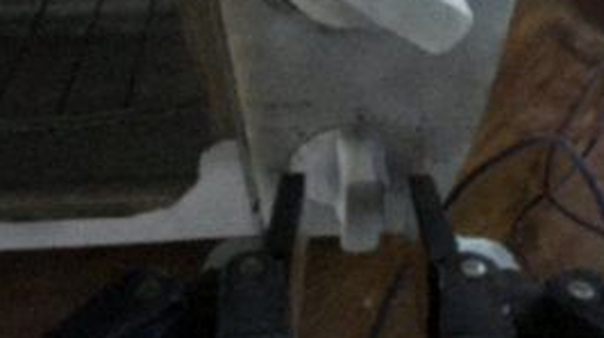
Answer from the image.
<question>Along the approach axis only, how far from the fingertips to the surface at (539, 107)? Tell me briefly.</question>
<answer>Something like 114 millimetres.</answer>
<question>How far sideways must you move the gripper to be aligned with the surface at (539, 107)? Tell me briefly.</question>
<answer>About 92 millimetres right, I think.</answer>
